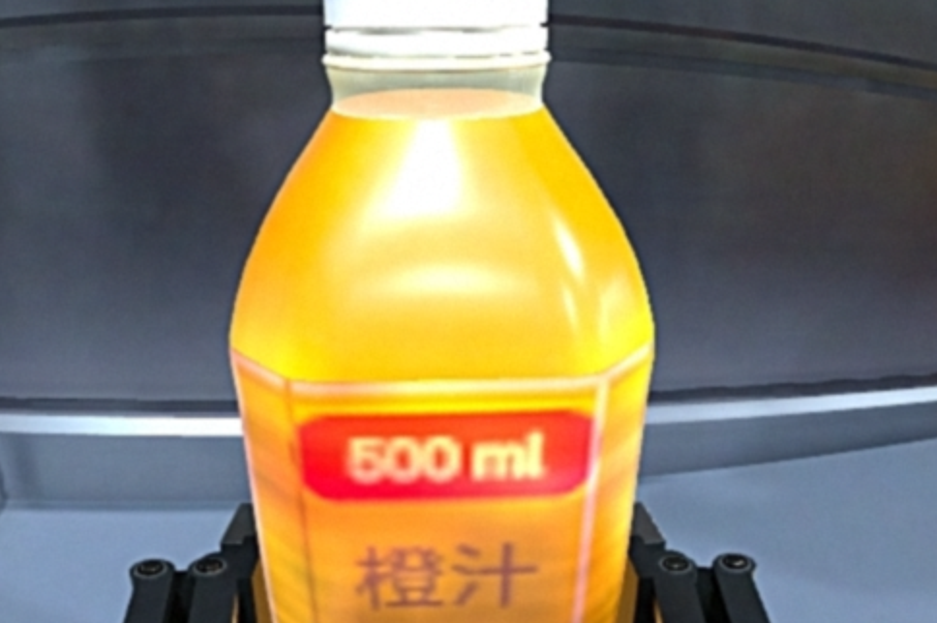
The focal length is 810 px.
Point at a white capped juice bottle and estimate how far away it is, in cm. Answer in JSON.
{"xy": [504, 432], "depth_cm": 10.4}
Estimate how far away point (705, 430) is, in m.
0.358
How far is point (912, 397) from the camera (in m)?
0.372
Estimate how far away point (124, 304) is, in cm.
30.3
